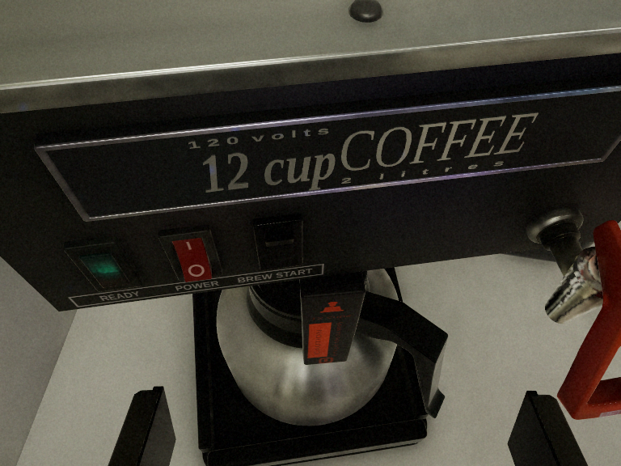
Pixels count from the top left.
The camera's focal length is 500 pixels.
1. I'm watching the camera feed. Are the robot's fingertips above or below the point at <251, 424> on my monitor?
above
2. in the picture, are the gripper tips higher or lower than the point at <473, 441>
higher
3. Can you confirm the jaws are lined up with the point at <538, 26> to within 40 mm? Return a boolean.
false
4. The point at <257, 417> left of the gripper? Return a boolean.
true
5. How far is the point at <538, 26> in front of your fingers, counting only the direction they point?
2.3 cm
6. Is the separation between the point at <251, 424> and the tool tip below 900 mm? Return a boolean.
true
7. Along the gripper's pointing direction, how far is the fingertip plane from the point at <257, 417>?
20.8 cm
